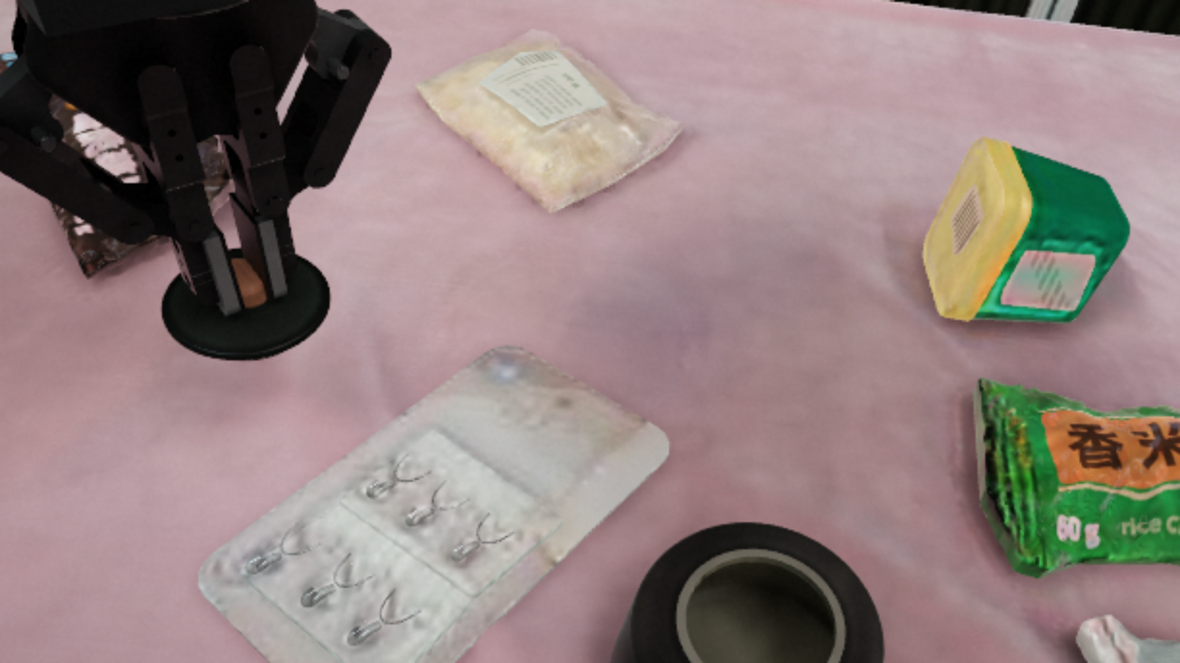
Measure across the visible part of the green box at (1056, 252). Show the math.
Real span ≈ 8.4 cm
Opposite edges: (1041, 321), (1075, 167)
Span in the image = √((1075 - 1041)² + (321 - 167)²) = 158 px
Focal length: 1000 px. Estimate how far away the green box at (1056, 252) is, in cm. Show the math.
Distance from the camera = focal length · real span / span in the image = 1000 · 8.4 / 158 = 53.2 cm
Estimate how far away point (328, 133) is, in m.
0.349
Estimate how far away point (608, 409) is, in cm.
46.6
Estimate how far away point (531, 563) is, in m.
0.402
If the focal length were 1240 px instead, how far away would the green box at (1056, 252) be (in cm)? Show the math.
Distance from the camera = focal length · real span / span in the image = 1240 · 8.4 / 158 = 65.9 cm
